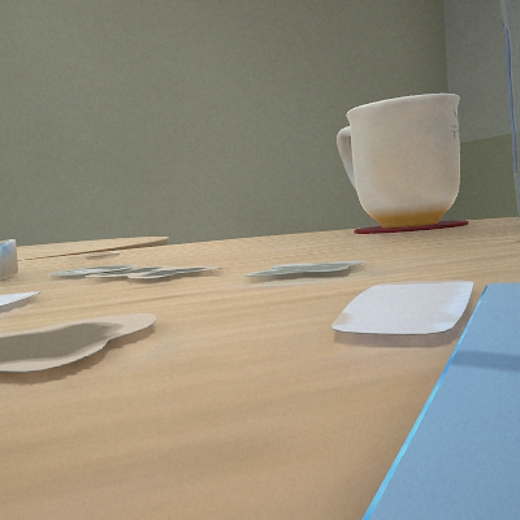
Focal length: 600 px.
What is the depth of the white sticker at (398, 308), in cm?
13.2
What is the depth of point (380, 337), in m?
0.12
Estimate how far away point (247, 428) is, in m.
0.08
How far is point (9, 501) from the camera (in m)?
0.06
